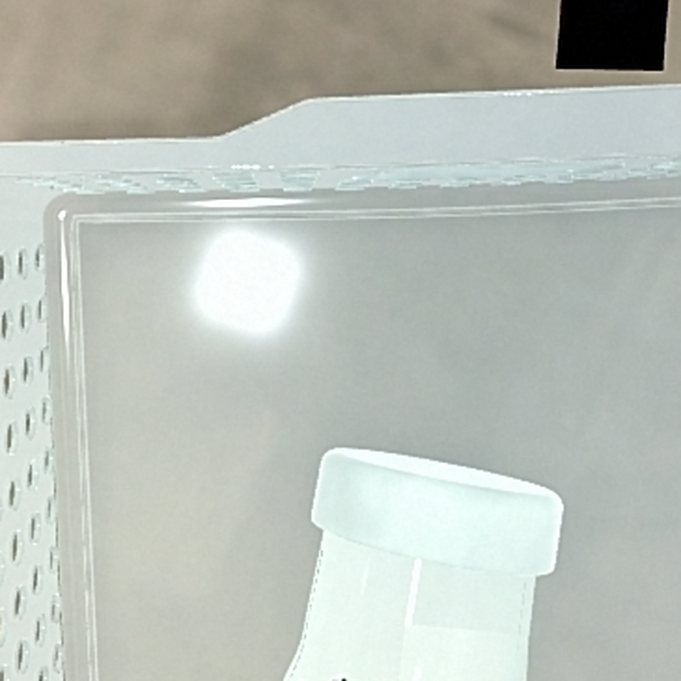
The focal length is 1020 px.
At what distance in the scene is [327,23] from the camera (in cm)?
24.0

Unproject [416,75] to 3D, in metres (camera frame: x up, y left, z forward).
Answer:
(0.064, -0.018, 0.243)

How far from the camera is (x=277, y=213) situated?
0.801 feet

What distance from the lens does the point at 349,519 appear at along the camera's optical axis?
210 millimetres

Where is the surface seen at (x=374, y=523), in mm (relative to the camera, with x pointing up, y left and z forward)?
(-36, -6, 206)

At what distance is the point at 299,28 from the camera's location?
24.0cm

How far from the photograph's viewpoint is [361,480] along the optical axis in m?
0.21

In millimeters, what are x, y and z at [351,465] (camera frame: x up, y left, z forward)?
(-26, -2, 213)

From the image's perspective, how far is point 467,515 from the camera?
0.664 ft

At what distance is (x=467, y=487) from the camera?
0.20 meters

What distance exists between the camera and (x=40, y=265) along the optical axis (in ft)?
0.78

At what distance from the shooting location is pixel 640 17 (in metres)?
0.02
